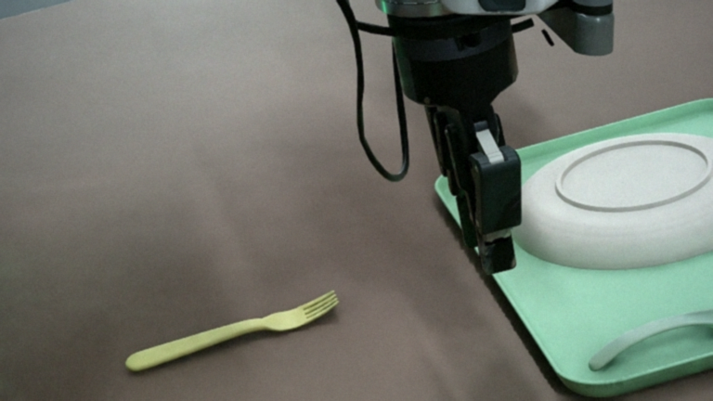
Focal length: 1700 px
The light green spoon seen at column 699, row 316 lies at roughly 1.1 meters from the camera.
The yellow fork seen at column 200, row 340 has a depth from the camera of 1.2 meters.
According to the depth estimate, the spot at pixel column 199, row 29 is 1.9 meters from the camera.
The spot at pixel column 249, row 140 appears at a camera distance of 1.6 meters.
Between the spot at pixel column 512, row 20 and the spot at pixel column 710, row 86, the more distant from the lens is the spot at pixel column 512, row 20.
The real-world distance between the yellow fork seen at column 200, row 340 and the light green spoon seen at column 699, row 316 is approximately 0.4 meters.
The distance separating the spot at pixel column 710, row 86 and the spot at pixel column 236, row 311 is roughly 0.5 meters.
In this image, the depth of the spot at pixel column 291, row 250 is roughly 1.4 meters.
